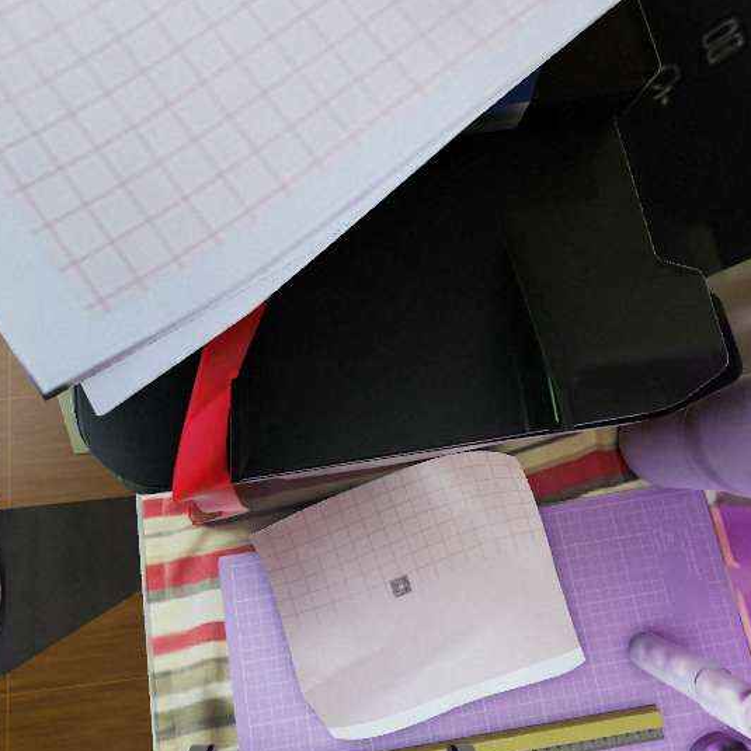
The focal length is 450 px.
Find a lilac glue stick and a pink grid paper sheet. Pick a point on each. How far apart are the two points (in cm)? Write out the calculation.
Lilac glue stick: pixel (654, 649), depth ≈ 36.3 cm
Pink grid paper sheet: pixel (393, 649), depth ≈ 37.5 cm
Difference across the image ≈ 21.0 cm
Depth difference = 37.5 - 36.3 = 1.2 cm
Distance = √(difference across the image² + depth difference²) = √(21.0² + 1.2²) = 21.0 cm
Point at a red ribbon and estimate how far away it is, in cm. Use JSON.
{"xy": [197, 461], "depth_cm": 19.5}
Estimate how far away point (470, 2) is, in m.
0.150
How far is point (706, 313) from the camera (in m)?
0.223
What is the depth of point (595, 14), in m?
0.149
